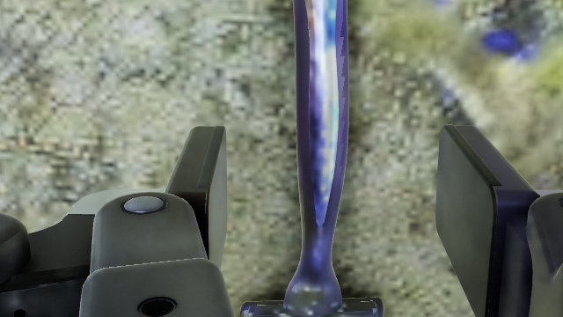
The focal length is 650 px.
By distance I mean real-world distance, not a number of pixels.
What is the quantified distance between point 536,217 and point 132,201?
48mm

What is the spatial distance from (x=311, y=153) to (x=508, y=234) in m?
0.07

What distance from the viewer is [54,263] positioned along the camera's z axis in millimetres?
74

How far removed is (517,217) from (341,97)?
0.210 feet

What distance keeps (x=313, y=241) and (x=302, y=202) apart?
10mm

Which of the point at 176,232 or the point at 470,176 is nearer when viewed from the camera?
the point at 176,232

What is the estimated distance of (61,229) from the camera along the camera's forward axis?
0.08 meters

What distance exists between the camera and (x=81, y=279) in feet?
0.24

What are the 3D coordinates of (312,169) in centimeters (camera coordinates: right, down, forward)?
(0.7, 0.2, 14.8)

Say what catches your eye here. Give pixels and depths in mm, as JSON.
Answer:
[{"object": "purple-blue razor", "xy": [328, 143], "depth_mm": 145}]

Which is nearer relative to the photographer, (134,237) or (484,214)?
(134,237)

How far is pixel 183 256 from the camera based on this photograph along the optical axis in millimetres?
65

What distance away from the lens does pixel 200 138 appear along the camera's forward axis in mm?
111

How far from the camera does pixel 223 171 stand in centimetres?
11.5

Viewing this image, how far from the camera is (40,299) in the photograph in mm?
72

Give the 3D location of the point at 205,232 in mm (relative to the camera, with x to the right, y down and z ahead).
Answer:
(-10, 10, 88)

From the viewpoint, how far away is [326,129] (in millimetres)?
144
